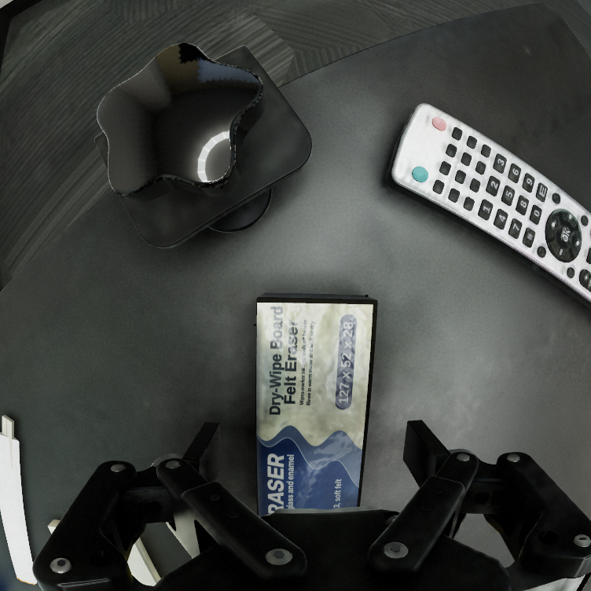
In which direction and by how much should the end effector translate sideways to align with the white stick located at [7, 473]? I need it in centimetres. No need to be exact.
Answer: 22 centimetres left
Gripper needs to face the spot at pixel [372, 62]. What's the shift across and up/down? I need it in centimetres. No need to be exact.
Answer: 4 centimetres right; 20 centimetres up
How big is the gap between the gripper tips and the spot at pixel [144, 345]? I need it in centimetres. No need to be exact.
Answer: approximately 10 centimetres
